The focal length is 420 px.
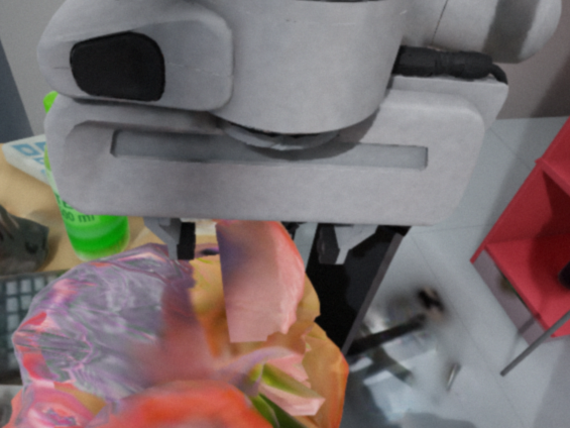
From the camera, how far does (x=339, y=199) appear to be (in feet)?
0.694

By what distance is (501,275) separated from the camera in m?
1.470

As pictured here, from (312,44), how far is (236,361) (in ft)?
0.741

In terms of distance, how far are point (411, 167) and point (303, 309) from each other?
16.2 cm

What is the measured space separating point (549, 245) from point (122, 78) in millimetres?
1738

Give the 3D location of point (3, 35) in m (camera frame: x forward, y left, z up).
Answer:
(1.465, 1.002, 0.634)

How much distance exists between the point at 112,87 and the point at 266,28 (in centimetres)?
5.9

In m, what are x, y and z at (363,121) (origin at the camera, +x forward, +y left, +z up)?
(0.179, -0.033, 0.039)

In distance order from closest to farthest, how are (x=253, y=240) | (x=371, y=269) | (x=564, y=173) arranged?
(x=253, y=240), (x=371, y=269), (x=564, y=173)

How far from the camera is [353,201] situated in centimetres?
21.3

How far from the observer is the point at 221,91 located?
14.0cm

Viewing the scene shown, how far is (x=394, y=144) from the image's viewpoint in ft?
0.634

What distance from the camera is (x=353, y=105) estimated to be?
5.92 inches

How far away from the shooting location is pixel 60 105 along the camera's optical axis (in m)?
0.156

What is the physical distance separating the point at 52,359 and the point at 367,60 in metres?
0.272

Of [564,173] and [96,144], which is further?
[564,173]

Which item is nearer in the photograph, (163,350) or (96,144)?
(96,144)

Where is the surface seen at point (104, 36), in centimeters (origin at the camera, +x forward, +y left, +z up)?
(13.3, 5.8, 5.7)

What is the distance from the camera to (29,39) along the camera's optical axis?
149.6 cm

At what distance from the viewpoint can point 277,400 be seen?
294mm

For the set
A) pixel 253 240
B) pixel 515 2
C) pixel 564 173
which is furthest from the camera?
pixel 564 173

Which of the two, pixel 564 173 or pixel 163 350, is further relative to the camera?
pixel 564 173

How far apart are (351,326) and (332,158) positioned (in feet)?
2.654
